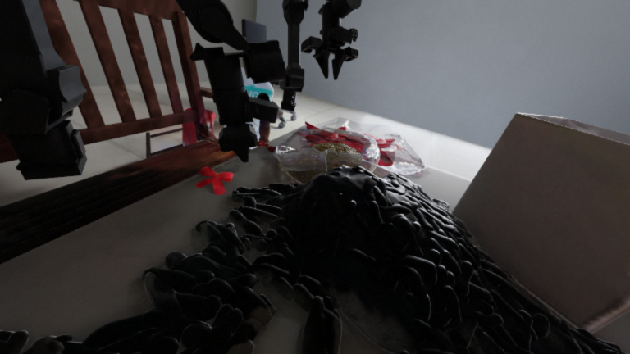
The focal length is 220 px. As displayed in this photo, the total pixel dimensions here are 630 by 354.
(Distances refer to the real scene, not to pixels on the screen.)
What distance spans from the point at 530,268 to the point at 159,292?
1.603ft

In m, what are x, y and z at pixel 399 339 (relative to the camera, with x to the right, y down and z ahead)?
(0.087, 0.169, 0.231)

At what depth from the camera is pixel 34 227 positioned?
21.99 inches

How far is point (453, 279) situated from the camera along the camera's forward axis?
280 millimetres

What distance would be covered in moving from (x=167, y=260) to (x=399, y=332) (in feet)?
0.88

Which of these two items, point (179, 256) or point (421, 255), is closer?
point (179, 256)

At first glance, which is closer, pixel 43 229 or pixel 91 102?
pixel 43 229

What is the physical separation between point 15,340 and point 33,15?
364 millimetres

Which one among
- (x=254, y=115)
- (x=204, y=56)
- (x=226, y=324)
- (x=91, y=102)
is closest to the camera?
(x=226, y=324)

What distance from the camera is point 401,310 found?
24.9 cm

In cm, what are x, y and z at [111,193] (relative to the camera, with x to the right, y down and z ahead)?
(-64.9, 5.4, 71.2)

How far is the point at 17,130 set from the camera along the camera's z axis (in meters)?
0.30

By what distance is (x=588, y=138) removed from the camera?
271 millimetres

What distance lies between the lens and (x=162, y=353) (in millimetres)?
185

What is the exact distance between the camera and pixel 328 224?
12.30 inches

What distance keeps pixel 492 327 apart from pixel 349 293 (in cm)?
17.1

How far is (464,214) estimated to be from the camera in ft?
1.32
